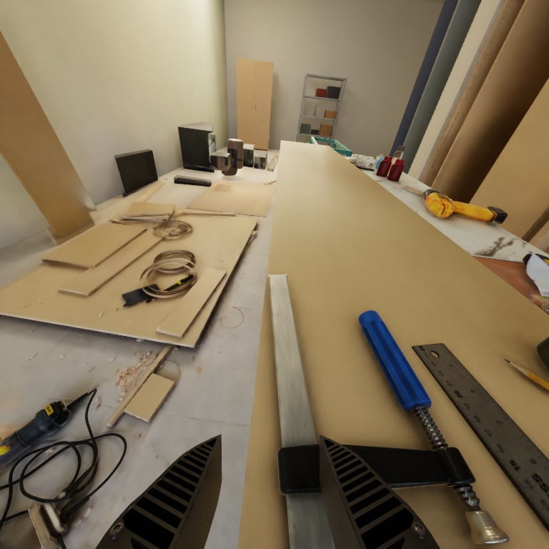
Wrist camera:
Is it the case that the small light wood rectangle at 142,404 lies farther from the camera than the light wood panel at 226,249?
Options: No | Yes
No
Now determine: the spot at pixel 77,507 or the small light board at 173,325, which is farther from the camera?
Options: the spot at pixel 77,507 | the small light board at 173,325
the small light board at 173,325
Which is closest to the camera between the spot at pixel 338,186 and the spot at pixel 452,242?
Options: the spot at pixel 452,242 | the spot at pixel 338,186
the spot at pixel 452,242
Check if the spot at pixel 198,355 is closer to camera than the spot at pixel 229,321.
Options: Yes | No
Yes
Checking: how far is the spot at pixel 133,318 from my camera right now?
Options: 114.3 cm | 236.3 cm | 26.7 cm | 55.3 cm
114.3 cm
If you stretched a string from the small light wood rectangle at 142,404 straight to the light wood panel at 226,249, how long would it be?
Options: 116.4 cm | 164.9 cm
116.4 cm
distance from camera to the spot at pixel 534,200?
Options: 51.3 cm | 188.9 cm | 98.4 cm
98.4 cm
